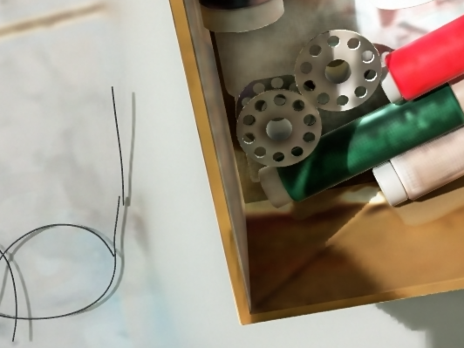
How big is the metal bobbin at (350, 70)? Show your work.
Real size ≈ 2.1 cm
Endpoints: (295, 70), (382, 70)
Size in pixels = 382 − 295 = 87 px
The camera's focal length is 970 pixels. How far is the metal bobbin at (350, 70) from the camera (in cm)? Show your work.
Distance from the camera = focal length × real size ÷ size in pixels = 970 × 2.1 ÷ 87 = 23.4 cm
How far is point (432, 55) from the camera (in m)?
0.230
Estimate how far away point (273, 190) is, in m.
0.243
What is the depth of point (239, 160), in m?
0.255
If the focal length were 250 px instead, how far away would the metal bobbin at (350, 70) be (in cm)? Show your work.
Distance from the camera = focal length × real size ÷ size in pixels = 250 × 2.1 ÷ 87 = 6.0 cm
